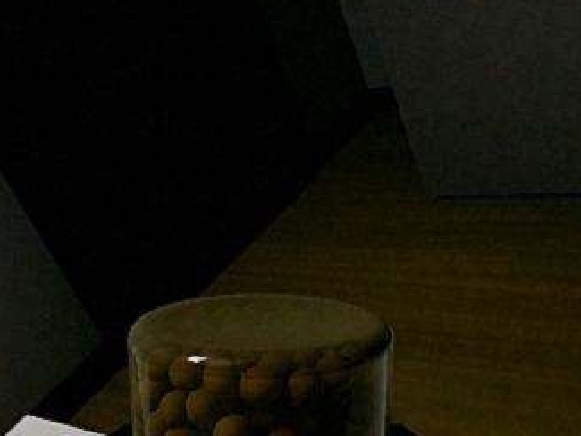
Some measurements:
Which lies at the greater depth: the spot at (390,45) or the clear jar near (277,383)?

the spot at (390,45)

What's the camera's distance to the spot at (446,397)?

1.46 meters

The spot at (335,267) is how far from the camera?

2.00 meters

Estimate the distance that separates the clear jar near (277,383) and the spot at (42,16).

1.79 meters

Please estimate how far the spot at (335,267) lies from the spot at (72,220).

0.61 meters

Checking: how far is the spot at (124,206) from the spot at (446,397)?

0.89 meters

